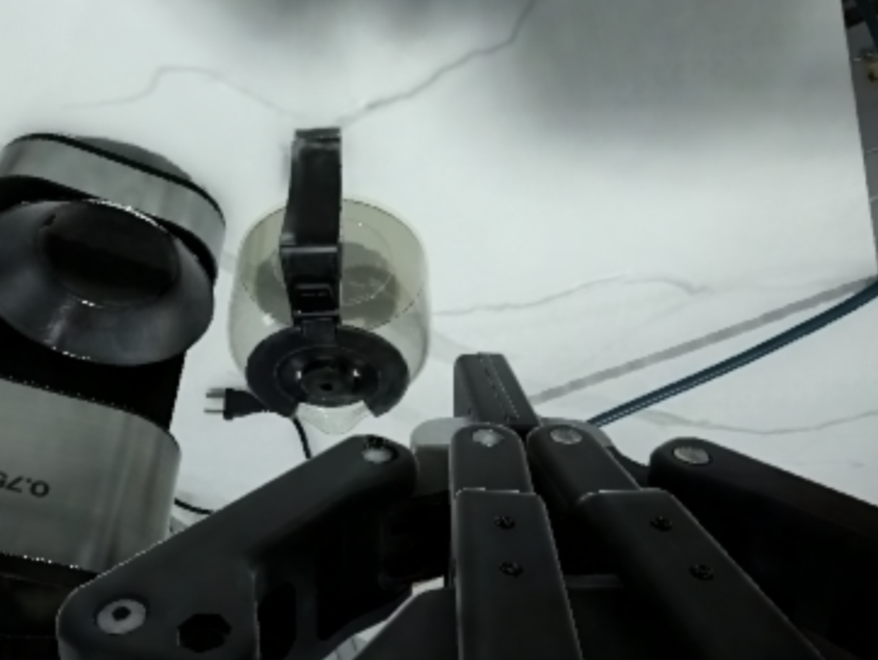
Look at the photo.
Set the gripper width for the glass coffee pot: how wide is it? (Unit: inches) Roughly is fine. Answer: 5 in.
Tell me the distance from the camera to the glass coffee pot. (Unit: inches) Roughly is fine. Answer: 16 in.
